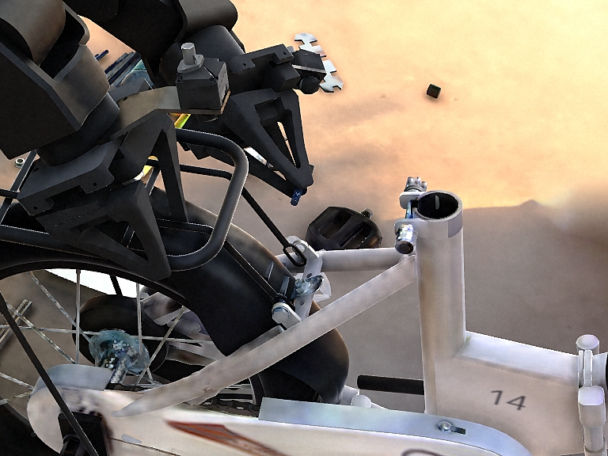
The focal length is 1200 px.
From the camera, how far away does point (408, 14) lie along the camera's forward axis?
1735mm

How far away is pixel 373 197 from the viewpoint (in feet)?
4.695

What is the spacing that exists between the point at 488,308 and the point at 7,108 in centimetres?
75.2

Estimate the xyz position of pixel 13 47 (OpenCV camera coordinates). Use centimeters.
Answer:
(-16.2, -10.1, 67.2)

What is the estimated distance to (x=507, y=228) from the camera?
4.679 ft

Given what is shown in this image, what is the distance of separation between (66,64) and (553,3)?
4.139 ft

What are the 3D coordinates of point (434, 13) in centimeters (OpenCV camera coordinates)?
(19.0, -31.3, 174.7)

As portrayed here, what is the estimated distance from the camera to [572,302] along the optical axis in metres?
1.350

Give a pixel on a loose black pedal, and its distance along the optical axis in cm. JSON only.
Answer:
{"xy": [355, 228], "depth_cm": 135.5}

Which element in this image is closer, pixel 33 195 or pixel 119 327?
pixel 33 195

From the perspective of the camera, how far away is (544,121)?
5.231 ft

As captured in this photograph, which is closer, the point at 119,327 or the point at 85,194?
the point at 85,194

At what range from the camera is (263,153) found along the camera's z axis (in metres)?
0.916

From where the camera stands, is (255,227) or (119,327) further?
(255,227)

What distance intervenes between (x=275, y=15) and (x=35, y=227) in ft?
2.937

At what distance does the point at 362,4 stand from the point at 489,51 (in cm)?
19.7

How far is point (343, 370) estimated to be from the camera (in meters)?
0.895

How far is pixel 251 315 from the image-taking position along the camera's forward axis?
0.842 meters
